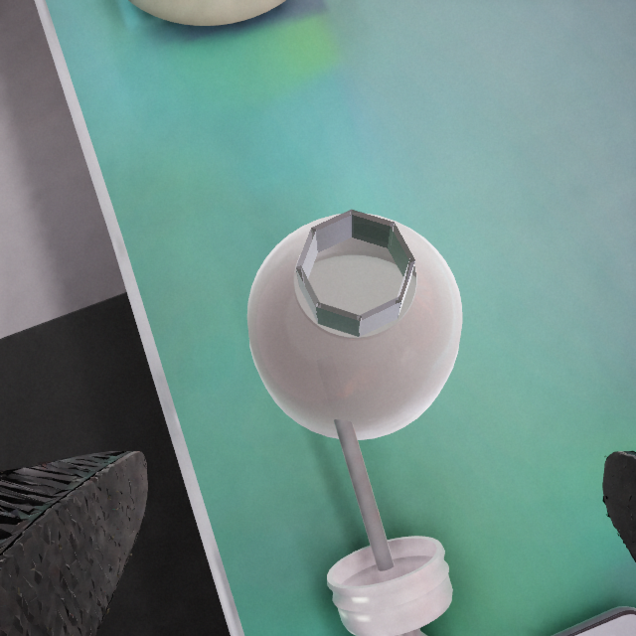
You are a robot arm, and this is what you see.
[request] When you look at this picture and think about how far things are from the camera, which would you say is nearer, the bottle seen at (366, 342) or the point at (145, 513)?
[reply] the bottle seen at (366, 342)
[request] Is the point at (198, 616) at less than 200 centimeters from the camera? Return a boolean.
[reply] true
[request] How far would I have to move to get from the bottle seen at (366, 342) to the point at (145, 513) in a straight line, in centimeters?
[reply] 54.6 centimeters
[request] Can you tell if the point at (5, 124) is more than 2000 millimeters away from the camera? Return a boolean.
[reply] false
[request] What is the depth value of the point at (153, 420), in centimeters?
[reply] 71.2 centimeters
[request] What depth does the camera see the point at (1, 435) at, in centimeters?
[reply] 71.4 centimeters
